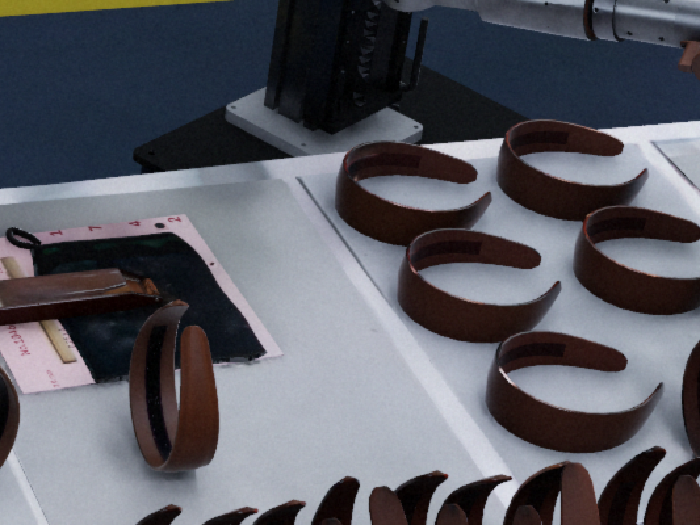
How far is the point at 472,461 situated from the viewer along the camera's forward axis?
2.30 metres

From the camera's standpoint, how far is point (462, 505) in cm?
210.2

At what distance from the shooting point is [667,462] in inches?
92.06

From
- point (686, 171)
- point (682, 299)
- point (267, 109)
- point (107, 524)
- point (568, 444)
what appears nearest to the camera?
point (107, 524)

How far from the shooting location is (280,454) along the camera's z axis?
89.32 inches

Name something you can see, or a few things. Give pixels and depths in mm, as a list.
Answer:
- pink printed card (32, 345): 2341 mm
- brown headband (156, 433): 2251 mm

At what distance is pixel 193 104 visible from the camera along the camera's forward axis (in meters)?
4.21

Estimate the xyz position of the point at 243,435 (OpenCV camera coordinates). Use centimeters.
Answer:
(-8.7, 14.1, 228.4)

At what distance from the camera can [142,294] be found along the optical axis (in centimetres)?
239.9

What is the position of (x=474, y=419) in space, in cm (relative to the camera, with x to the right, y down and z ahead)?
(10.5, 13.2, 235.0)

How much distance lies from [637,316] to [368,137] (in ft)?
3.10

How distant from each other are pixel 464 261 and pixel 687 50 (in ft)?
1.24

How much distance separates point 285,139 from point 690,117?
3.949 ft

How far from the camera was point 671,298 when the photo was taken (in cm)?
251.6

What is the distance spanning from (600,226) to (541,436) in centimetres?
34.4

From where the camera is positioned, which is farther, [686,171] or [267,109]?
[267,109]

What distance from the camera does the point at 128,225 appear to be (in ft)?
8.27

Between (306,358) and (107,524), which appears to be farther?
(306,358)
